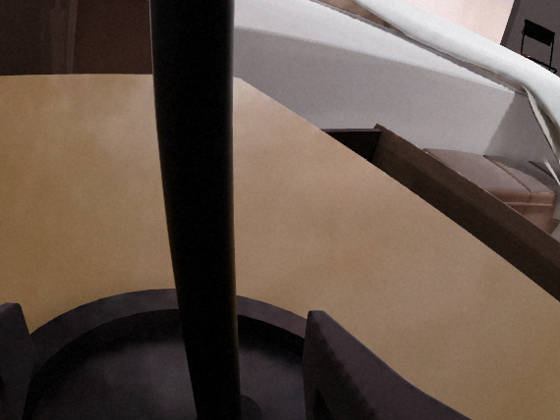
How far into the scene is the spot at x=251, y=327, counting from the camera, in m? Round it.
~0.19 m.
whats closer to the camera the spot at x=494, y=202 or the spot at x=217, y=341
The spot at x=217, y=341.
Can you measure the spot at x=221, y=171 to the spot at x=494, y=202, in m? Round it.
~0.61 m.
